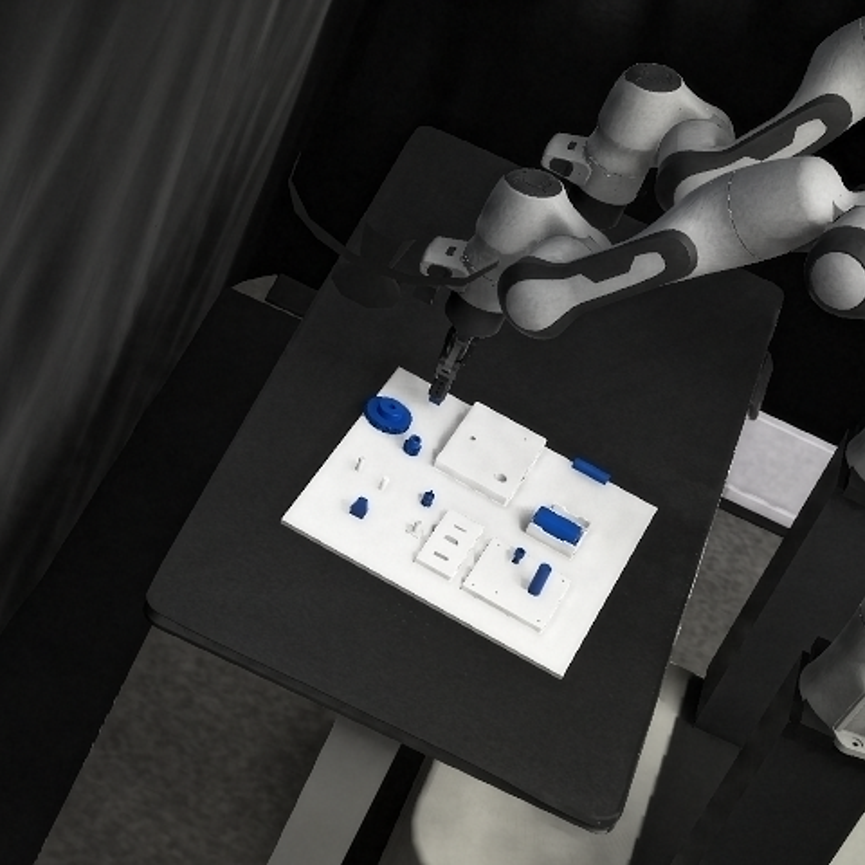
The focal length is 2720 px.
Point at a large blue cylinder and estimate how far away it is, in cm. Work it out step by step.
Pixel: (557, 525)
Edge pixels: (537, 515), (579, 538)
Apparent size = sqrt((579 - 537)^2 + (538 - 515)^2) = 48 px
True size ≈ 6.0 cm
Depth = focal length * true size / apparent size = 2720 * 6.0 / 48 = 340.0 cm
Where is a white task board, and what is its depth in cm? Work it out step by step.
Pixel: (487, 523)
Edge pixels: (342, 441), (610, 591)
Apparent size = sqrt((610 - 342)^2 + (591 - 441)^2) = 307 px
True size ≈ 38.2 cm
Depth = focal length * true size / apparent size = 2720 * 38.2 / 307 = 338.4 cm
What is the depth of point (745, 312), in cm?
393.9
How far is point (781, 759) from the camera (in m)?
3.339
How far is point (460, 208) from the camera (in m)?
3.898
